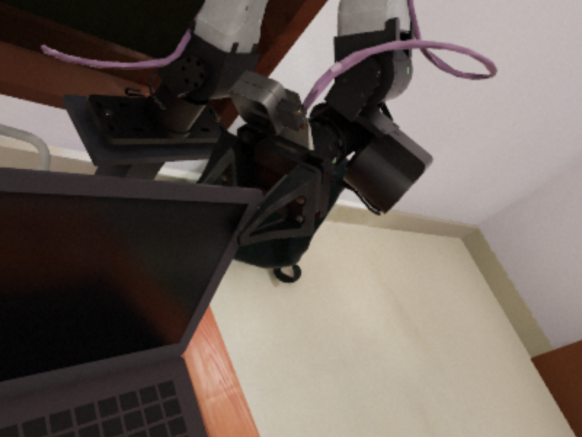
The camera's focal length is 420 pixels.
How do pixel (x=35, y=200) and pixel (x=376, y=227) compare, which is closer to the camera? Pixel (x=35, y=200) is closer.
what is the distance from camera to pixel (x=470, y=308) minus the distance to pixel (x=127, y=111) About 1.450m further away.
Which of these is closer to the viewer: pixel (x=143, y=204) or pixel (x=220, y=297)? Going with pixel (x=143, y=204).
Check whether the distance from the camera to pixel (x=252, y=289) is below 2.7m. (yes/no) yes
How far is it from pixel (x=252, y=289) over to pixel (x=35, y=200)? It comes to 0.969m.
